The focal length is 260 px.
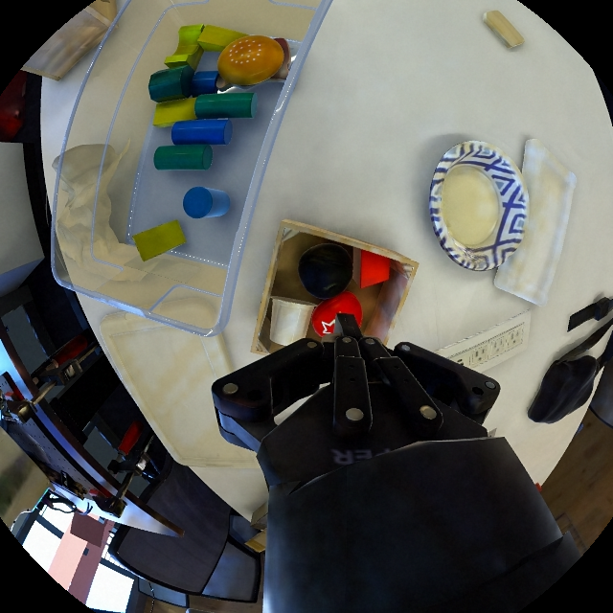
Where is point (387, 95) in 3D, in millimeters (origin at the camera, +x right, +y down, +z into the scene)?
(91, -237, 209)

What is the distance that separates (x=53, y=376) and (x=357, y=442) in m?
0.40

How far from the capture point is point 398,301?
0.24 m

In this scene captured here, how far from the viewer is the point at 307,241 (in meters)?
0.27

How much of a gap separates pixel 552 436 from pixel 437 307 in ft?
2.50

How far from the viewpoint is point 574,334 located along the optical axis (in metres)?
0.33

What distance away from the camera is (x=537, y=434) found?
0.45 m

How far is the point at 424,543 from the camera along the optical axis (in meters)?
0.02

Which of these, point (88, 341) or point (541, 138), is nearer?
point (541, 138)

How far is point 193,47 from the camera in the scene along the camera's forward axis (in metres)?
0.16

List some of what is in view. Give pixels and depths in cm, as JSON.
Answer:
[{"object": "toy bun", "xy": [266, 53], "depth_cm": 16.5}, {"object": "black juggling ball", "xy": [328, 261], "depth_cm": 22.9}, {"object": "white power strip", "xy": [469, 350], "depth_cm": 32.6}, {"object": "blue patterned bowl", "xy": [480, 221], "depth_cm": 25.9}, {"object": "blue cylinder", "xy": [187, 130], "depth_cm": 19.6}]

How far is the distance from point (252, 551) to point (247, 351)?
146.8 cm

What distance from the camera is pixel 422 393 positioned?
0.08 m

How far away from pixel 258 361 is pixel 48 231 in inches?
68.88

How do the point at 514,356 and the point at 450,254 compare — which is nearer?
the point at 450,254

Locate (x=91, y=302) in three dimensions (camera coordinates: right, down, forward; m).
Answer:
(-0.329, -0.007, 0.295)

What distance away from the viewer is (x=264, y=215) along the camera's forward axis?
0.26 m

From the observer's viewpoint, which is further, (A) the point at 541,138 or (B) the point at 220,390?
(A) the point at 541,138
